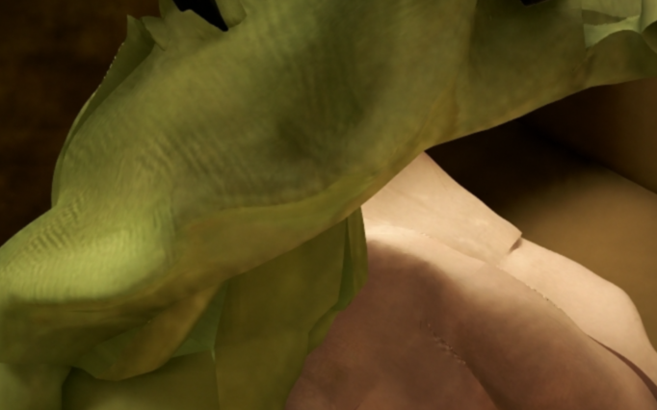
* **pixel (325, 341) depth:** 32 centimeters.
* **closest between pixel (235, 109) and pixel (362, 324):** Pixel (235, 109).
* **d(pixel (227, 44), pixel (325, 341)):** 11 centimeters.
* **nearest to cam (pixel (275, 318)|pixel (68, 208)):** Pixel (68, 208).
* **pixel (369, 60) depth:** 22 centimeters.
* **pixel (227, 44) range from camera:** 24 centimeters.
* **Euclidean pixel (362, 324)–pixel (275, 318):** 4 centimeters.
